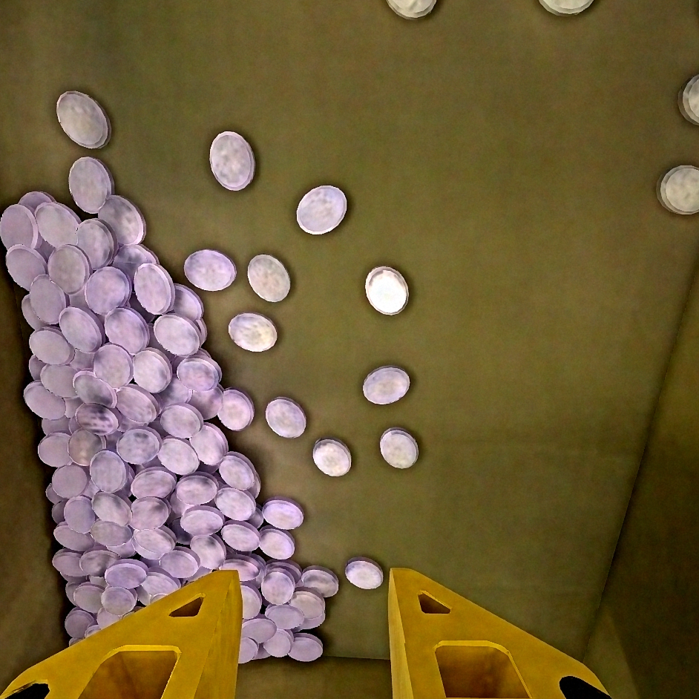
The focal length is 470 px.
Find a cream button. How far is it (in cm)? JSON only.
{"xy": [671, 186], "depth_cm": 10.5}
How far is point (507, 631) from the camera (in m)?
0.072
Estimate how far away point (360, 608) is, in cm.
15.4
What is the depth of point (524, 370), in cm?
12.4
